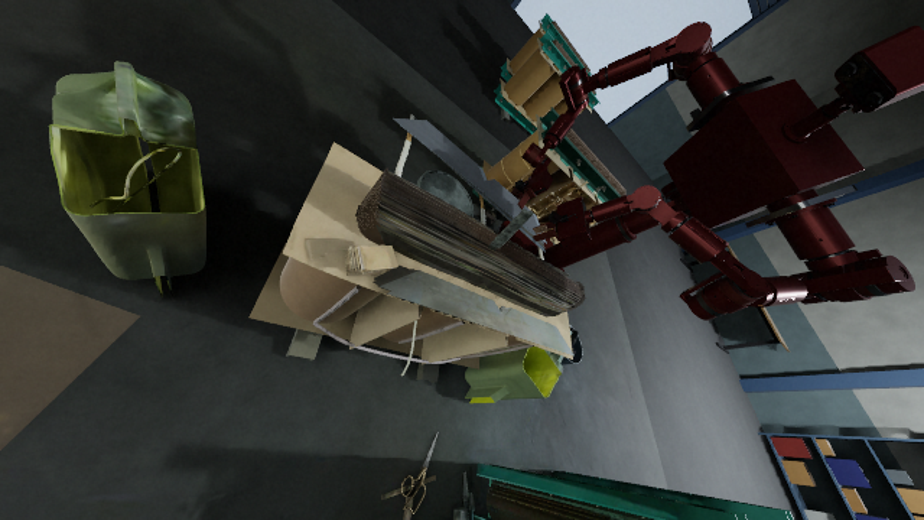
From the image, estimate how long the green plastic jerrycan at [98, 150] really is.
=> Around 17.6 in.
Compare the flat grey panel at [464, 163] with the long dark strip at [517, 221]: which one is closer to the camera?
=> The long dark strip.
